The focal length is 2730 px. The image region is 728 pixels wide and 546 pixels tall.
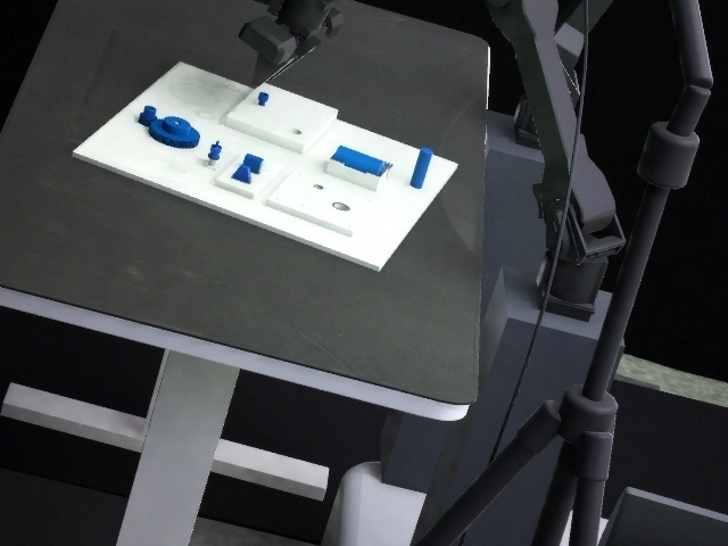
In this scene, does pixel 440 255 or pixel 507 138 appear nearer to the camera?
pixel 440 255

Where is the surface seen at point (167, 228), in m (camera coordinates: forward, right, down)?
(3.057, -0.220, -0.050)

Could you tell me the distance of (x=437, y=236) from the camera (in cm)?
324.5

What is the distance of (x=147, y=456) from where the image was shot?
3.015 metres

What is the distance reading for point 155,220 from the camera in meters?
3.067

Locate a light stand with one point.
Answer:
(667, 142)

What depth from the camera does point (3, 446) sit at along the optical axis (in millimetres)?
4006

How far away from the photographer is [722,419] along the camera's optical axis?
4.762 m

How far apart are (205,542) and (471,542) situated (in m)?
0.798

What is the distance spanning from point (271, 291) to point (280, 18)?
1.556ft

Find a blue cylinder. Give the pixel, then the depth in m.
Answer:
(418, 179), 3.336 m

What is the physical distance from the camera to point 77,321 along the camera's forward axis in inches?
111.91

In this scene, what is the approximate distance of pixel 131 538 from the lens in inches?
120.45

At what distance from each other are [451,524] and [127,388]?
5.498 ft

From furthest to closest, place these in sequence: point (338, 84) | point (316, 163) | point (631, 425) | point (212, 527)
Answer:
point (631, 425) → point (212, 527) → point (338, 84) → point (316, 163)

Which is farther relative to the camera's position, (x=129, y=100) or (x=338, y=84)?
(x=338, y=84)

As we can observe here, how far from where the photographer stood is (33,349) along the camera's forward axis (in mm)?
4297

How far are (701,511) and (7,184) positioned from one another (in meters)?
1.371

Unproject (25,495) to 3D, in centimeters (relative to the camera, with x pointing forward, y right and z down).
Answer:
(390.8, -48.5, 31.9)
